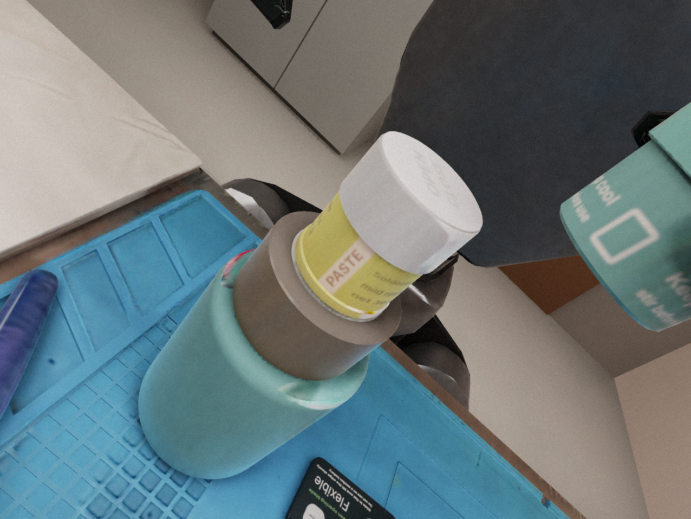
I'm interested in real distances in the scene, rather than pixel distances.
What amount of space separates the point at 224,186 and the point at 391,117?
163 mm

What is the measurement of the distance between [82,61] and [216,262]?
157mm

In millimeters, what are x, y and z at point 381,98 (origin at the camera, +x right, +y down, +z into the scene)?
(157, -701, 1864)

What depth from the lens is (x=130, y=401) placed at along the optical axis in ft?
0.563

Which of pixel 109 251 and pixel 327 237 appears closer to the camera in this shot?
pixel 327 237

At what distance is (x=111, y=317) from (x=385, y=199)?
14.8 cm

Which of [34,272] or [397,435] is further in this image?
[397,435]

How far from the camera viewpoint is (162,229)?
23.1cm

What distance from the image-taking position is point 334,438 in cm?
21.8

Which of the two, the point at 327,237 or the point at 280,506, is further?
the point at 280,506

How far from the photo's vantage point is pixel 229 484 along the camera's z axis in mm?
175

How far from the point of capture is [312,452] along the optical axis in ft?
0.675

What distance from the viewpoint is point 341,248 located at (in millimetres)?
108

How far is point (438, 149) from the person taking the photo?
27.1 centimetres

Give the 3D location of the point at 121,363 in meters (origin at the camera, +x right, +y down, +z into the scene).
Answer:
(-0.093, 0.043, 0.178)

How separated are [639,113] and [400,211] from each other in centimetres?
17.4

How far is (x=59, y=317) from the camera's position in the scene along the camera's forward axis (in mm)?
174

